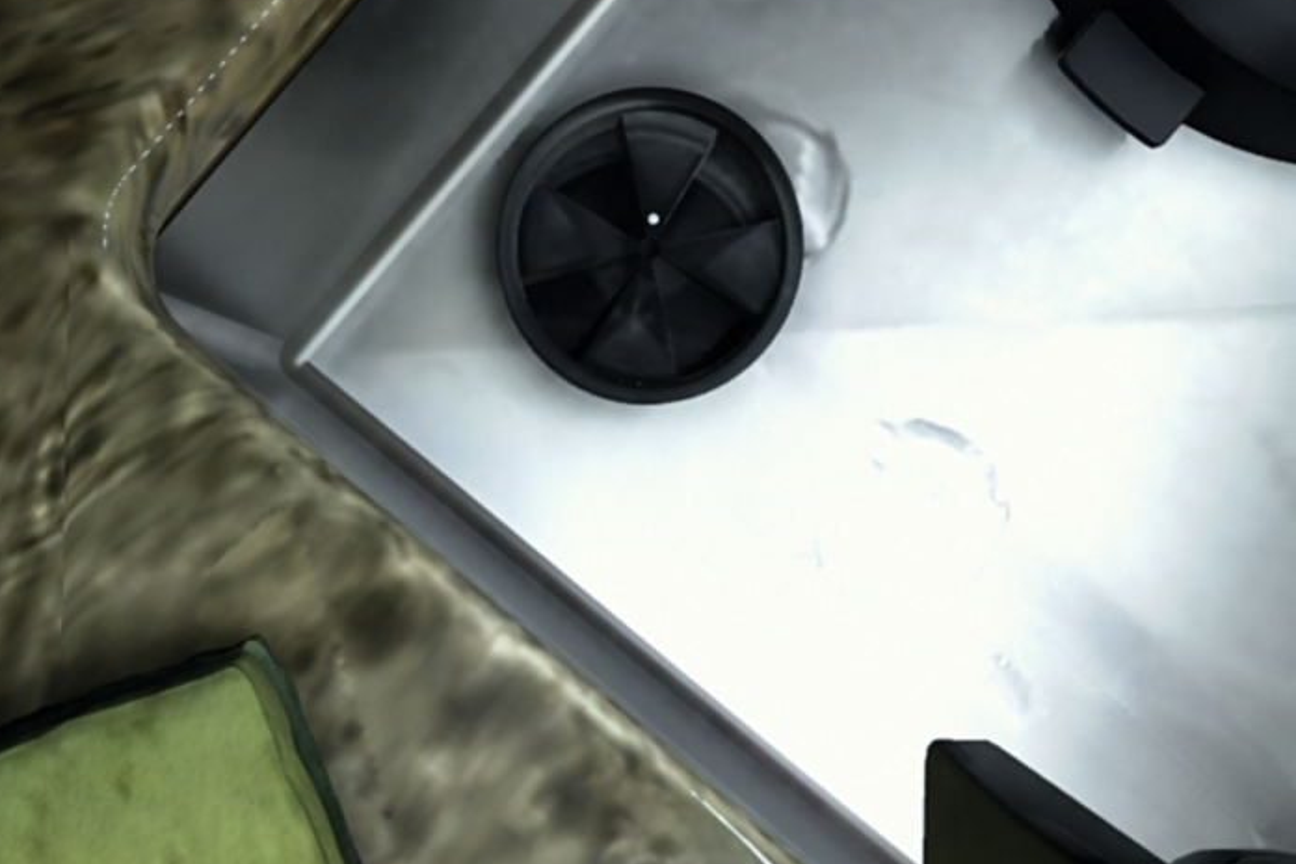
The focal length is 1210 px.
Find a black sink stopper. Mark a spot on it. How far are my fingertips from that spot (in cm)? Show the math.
Where the fingertips would meet: pixel (461, 808), depth ≈ 12.1 cm
Black sink stopper: pixel (748, 201), depth ≈ 34.5 cm
Forward = object depth − fingertip depth = 34.5 − 12.1 = 22.4 cm
Right of the fingertips ≈ 6.0 cm
Down from the fingertips ≈ -11.2 cm
Straight-line distance = √(forward² + right² + down²) = √(22.4² + 6.0² + (-11.2)²) = 25.8 cm
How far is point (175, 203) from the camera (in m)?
0.205
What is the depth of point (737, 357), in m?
0.330
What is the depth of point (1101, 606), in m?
0.356
